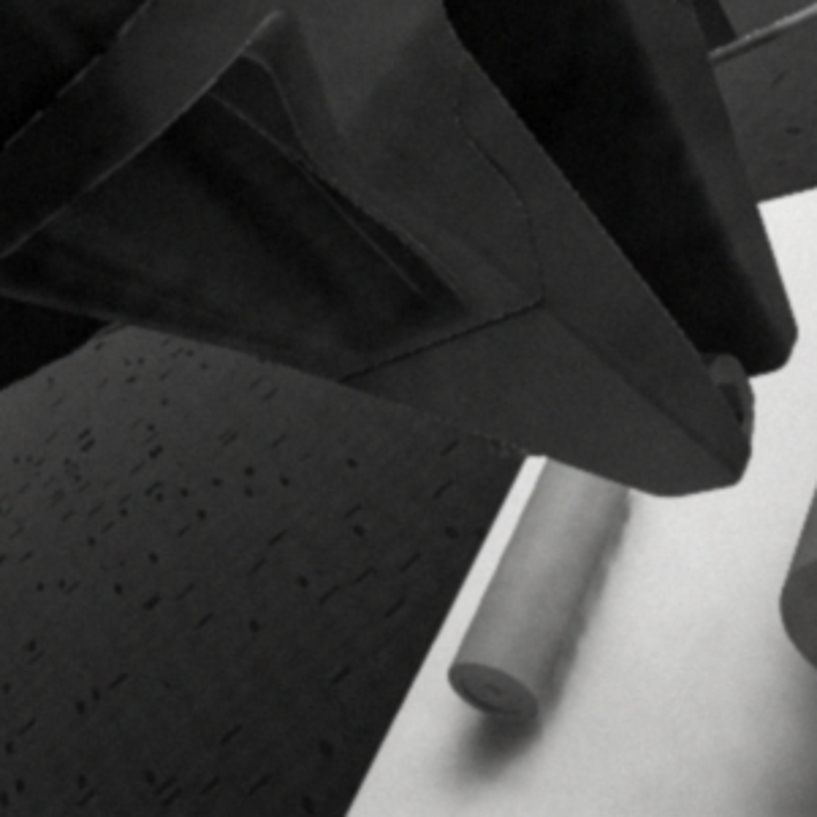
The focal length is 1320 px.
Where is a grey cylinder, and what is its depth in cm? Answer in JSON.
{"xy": [525, 584], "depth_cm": 20.8}
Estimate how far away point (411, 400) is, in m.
0.125
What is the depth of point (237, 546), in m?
0.319
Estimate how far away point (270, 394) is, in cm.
36.9
